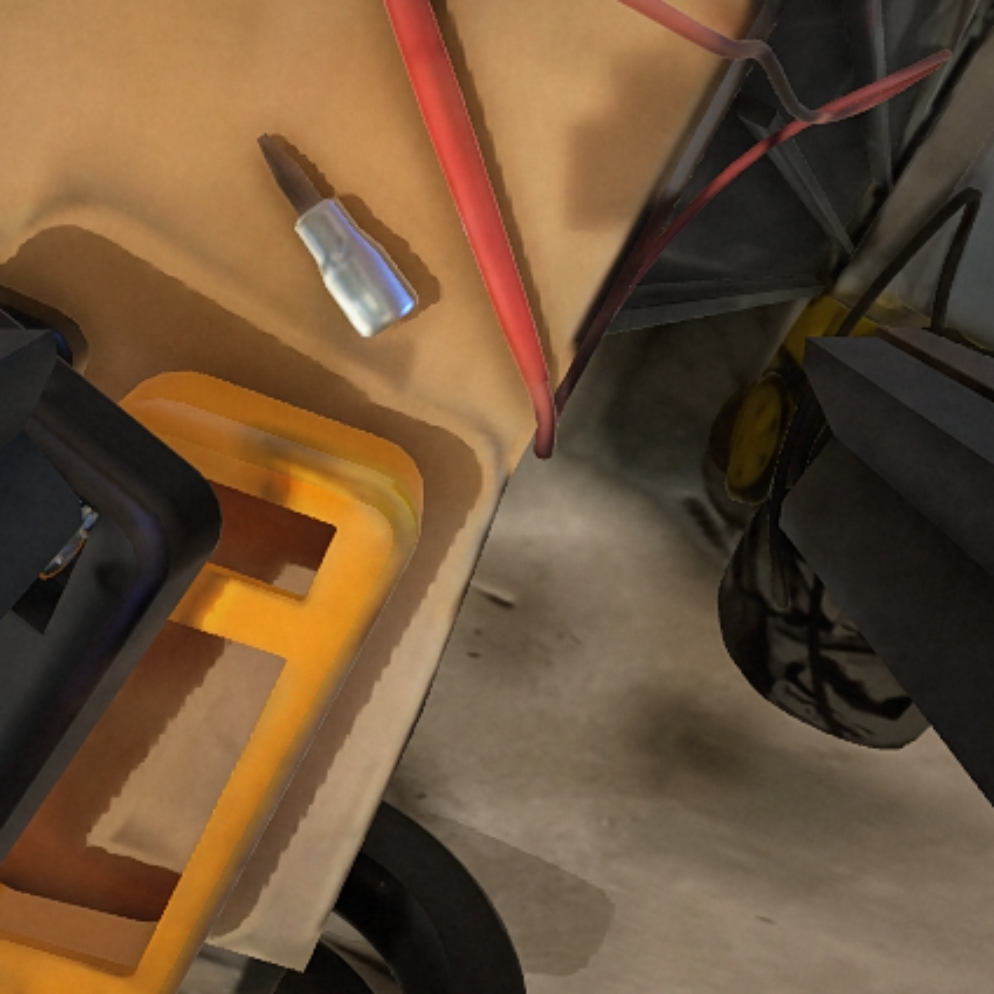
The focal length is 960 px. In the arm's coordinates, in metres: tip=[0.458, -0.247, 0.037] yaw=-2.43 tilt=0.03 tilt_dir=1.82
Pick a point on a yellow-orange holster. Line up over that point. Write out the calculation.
Yellow-orange holster: pixel (373, 497)
Where the gripper would land: (452, 229)
Gap right in the picture ≈ -0.017 m
Gap up in the picture ≈ -0.055 m
Picture right, in the arm's axes = (cos(yaw), sin(yaw)) = (cos(-2.43), sin(-2.43)) = (-0.757, -0.653)
Picture up, in the arm's axes = (-sin(yaw), cos(yaw)) = (0.653, -0.757)
Move = gap right * picture right + gap up * picture up = -0.017 * (-0.757, -0.653) + (-0.055) * (0.653, -0.757) = (-0.023, 0.053) m
Goal = tip + move = (0.458, -0.247) + (-0.023, 0.053) = (0.435, -0.194) m
Length of the move = sqrt((-0.023)^2 + 0.053^2) = 0.058 m
Lined up to begin with (within 0.02 m)? 0.058 >= 0.02, so no
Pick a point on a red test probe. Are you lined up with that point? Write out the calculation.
Red test probe: pixel (487, 246)
Where the gripper would land: (452, 229)
Gap right in the picture ≈ 0.009 m
Gap up in the picture ≈ -0.002 m
Picture right, in the arm's axes = (cos(yaw), sin(yaw)) = (cos(-2.43), sin(-2.43)) = (-0.757, -0.653)
Picture up, in the arm's axes = (-sin(yaw), cos(yaw)) = (0.653, -0.757)
Move = gap right * picture right + gap up * picture up = 0.009 * (-0.757, -0.653) + (-0.002) * (0.653, -0.757) = (-0.008, -0.004) m
Goal = tip + move = (0.458, -0.247) + (-0.008, -0.004) = (0.450, -0.251) m
Length of the move = sqrt((-0.008)^2 + (-0.004)^2) = 0.009 m
Lined up (within 0.02 m)? 0.009 < 0.02, so yes
